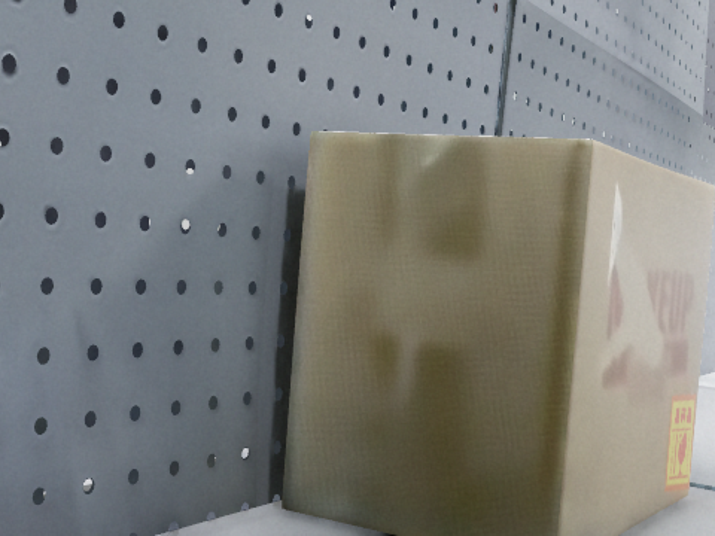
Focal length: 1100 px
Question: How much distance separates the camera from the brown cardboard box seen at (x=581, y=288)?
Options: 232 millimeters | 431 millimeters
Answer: 431 millimeters

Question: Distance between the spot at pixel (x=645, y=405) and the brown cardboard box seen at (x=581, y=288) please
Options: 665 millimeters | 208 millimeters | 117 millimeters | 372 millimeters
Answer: 117 millimeters

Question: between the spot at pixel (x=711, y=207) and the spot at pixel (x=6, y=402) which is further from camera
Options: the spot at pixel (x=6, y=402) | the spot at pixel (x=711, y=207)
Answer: the spot at pixel (x=711, y=207)

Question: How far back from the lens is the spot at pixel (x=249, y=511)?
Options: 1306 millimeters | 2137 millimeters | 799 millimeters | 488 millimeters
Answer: 488 millimeters

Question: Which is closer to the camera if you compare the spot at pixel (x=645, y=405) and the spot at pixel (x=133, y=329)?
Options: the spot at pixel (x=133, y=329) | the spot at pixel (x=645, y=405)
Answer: the spot at pixel (x=133, y=329)

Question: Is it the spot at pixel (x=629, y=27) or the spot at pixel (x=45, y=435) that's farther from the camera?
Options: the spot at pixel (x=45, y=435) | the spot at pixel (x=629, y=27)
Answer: the spot at pixel (x=629, y=27)

